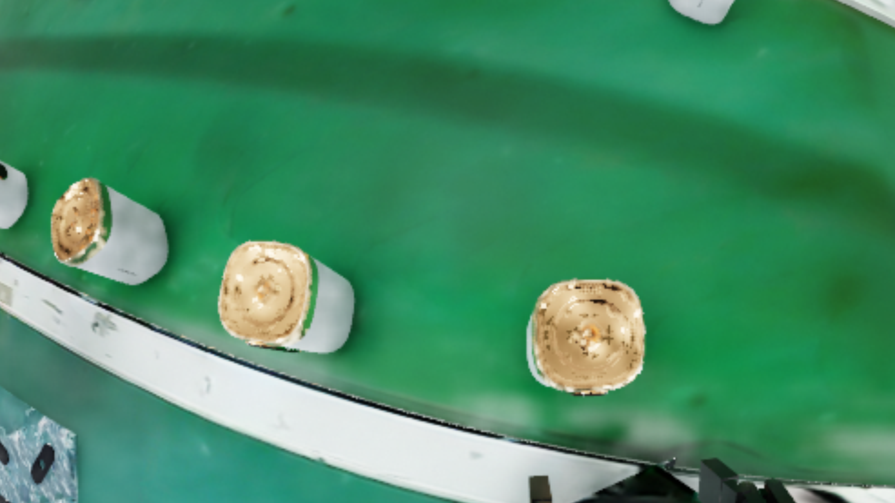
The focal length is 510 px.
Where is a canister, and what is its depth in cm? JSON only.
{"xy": [583, 322], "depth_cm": 21.9}
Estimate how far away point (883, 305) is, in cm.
30.0
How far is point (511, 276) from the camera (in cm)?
29.9
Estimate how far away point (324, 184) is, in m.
0.310
